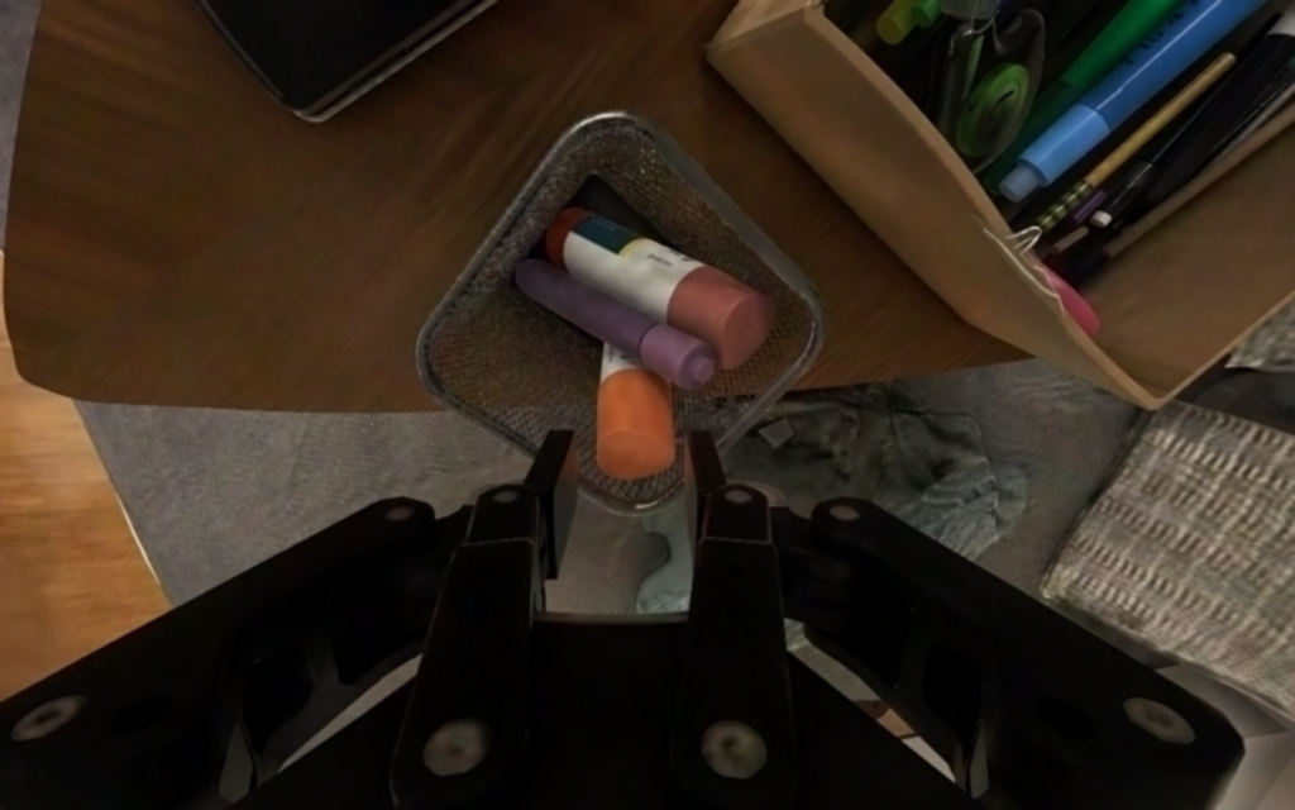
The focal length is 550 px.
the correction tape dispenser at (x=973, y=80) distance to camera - 182 mm.
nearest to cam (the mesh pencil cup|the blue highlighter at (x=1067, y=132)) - The mesh pencil cup.
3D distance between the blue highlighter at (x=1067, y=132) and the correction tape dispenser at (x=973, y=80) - 50 mm.
